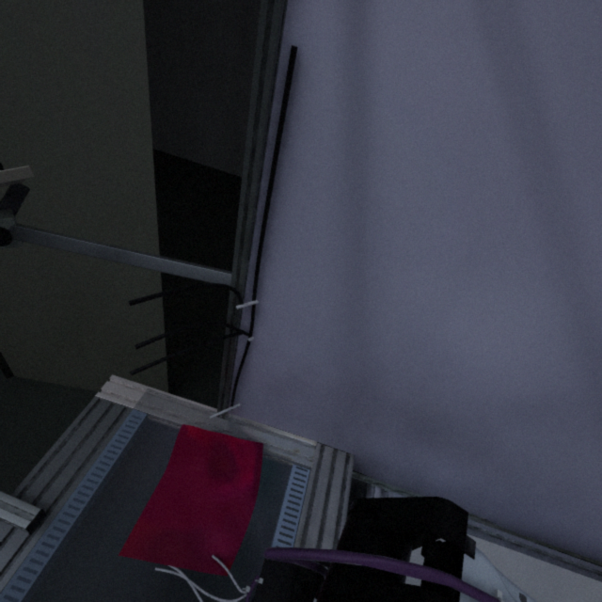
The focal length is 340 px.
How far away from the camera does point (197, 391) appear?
1.821m

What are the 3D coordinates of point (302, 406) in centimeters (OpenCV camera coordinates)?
(0.3, 21.9, 70.5)

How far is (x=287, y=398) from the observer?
27.50 inches

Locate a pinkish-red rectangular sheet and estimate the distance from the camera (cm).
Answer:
[199, 482], 64.4 cm

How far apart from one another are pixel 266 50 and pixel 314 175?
130 millimetres

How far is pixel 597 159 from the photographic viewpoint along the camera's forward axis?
0.335 metres

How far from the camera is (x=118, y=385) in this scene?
30.43 inches

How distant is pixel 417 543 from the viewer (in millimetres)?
302

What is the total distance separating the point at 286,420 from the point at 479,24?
705mm

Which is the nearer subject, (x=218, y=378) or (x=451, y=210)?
(x=451, y=210)

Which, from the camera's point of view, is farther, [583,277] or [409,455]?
[409,455]

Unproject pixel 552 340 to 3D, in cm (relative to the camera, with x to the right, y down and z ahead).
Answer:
(34.4, 5.3, 46.5)

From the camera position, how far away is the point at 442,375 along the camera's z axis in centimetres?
55.8

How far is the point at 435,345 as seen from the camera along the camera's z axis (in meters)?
0.525

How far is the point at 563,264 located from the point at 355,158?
0.277m

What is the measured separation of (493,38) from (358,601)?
469 mm

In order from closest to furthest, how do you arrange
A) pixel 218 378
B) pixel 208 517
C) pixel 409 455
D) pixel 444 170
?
pixel 444 170 → pixel 208 517 → pixel 409 455 → pixel 218 378

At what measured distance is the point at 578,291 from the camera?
16.41 inches
